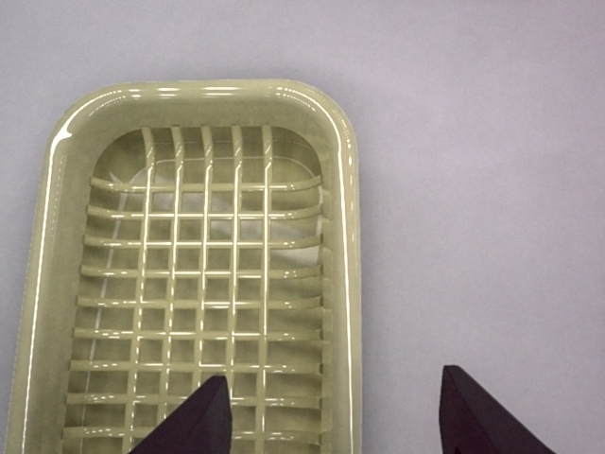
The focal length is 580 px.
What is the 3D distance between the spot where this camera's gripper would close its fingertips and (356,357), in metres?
0.02

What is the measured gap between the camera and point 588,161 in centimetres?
17.8

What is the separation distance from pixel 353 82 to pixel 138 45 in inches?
2.98

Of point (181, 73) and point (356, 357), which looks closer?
point (356, 357)

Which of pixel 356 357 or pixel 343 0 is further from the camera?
pixel 343 0

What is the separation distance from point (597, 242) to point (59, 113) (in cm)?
17.7

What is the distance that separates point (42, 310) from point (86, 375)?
0.03 metres

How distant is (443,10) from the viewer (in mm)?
194

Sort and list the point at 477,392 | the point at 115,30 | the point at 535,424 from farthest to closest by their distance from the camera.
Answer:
the point at 115,30 → the point at 535,424 → the point at 477,392

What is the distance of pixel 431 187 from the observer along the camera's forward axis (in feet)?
0.59

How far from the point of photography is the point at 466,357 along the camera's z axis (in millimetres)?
166

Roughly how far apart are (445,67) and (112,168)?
113 mm

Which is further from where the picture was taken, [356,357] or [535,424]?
[535,424]

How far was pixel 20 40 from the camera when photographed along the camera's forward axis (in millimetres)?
203

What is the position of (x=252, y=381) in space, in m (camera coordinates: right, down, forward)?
(-0.014, 0.045, 0.167)

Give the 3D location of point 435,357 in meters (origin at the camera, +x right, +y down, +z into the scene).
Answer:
(0.038, 0.038, 0.167)

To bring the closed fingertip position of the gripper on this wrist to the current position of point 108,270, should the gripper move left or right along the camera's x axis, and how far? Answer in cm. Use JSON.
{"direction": "left", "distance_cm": 6.1}

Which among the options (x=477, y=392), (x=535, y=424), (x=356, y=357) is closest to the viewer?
(x=477, y=392)

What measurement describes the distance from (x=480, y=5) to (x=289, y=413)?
0.479 ft

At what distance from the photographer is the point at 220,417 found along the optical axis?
0.11m

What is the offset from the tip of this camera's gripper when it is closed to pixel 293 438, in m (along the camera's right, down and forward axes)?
(-0.008, 0.021, 0.034)

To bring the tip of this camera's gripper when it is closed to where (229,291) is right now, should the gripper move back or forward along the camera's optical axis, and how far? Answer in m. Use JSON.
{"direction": "forward", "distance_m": 0.046}

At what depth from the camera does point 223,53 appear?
196 millimetres

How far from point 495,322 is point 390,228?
4.1cm

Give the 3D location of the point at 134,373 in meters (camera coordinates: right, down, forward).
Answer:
(-0.045, 0.039, 0.156)

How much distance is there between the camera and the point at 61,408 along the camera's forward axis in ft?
0.48

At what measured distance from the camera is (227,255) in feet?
0.58
